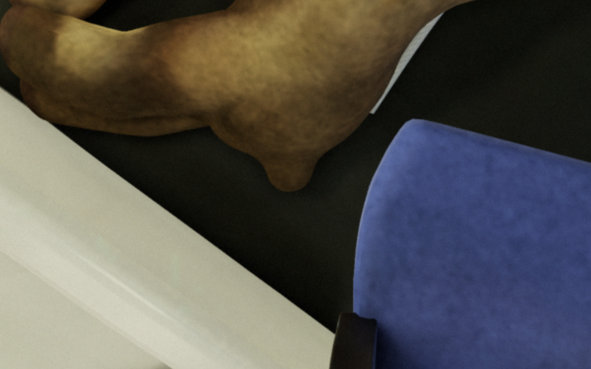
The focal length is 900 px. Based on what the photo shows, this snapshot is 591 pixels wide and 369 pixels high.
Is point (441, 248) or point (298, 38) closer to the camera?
point (441, 248)

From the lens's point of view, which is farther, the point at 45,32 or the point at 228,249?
the point at 228,249

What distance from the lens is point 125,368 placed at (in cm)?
34.8

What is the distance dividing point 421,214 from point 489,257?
0.014 meters

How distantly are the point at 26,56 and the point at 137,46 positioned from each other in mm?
34

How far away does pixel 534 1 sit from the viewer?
280 millimetres

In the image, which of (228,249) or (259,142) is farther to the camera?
(228,249)

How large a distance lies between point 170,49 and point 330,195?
0.079 m

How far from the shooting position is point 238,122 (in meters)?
0.275

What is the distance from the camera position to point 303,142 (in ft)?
0.903

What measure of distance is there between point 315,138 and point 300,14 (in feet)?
0.150

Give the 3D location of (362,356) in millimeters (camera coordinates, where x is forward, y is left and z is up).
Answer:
(140, -10, -27)

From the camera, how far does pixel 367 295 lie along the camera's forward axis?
154 mm

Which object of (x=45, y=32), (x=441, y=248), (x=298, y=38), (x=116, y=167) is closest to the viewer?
(x=441, y=248)

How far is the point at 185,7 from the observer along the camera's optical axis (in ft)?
0.983

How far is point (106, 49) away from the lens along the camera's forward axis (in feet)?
0.901

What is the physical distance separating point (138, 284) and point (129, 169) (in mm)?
106

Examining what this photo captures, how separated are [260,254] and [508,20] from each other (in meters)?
0.118

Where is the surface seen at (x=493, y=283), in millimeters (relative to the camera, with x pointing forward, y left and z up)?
(151, -33, -17)

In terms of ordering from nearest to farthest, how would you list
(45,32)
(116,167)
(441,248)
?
(441,248)
(45,32)
(116,167)

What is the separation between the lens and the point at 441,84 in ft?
0.964

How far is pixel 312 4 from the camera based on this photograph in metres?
0.237

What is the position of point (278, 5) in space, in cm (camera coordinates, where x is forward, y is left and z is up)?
(24.7, 0.5, 4.8)
